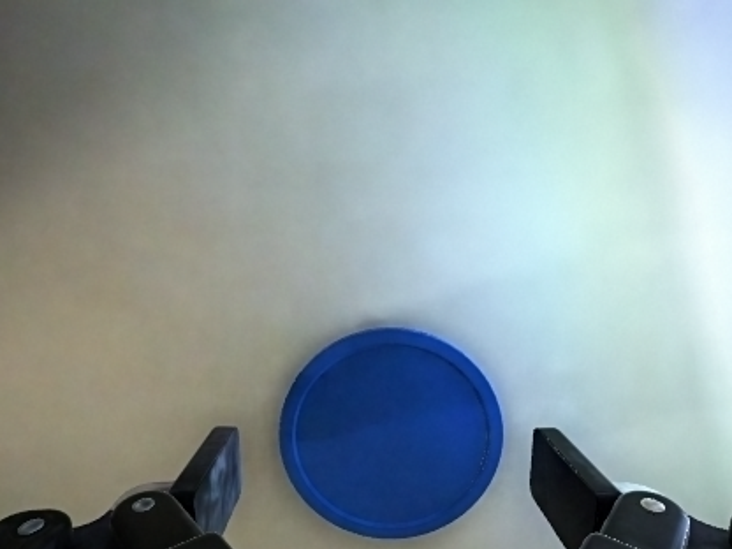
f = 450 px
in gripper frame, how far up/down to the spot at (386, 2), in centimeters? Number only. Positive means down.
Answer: -13
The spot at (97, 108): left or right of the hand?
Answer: left
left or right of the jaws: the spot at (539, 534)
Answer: right
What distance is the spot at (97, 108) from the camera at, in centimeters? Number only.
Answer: 14
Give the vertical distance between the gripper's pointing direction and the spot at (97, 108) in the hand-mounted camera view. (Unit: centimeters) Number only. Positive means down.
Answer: -10
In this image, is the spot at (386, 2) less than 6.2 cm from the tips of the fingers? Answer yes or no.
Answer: no
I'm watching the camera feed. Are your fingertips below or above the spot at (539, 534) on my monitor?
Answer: above
